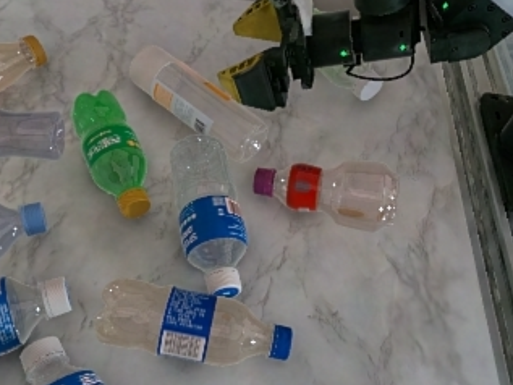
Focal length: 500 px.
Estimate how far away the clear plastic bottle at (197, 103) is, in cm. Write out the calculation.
Physical span ≈ 15.2 cm
Edge pixels: (157, 73), (260, 149)
Apparent span = √((260 - 157)² + (149 - 73)²) = 128 px
Depth = focal length · physical span / apparent span = 500 · 15.2 / 128 = 59.4 cm
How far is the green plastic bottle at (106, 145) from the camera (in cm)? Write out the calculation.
Physical span ≈ 5.7 cm
Edge pixels: (84, 155), (135, 133)
Apparent span = √((135 - 84)² + (155 - 133)²) = 56 px
Depth = focal length · physical span / apparent span = 500 · 5.7 / 56 = 50.9 cm
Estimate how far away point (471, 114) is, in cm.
70.6
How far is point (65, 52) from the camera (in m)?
0.682
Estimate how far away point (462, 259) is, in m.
0.547
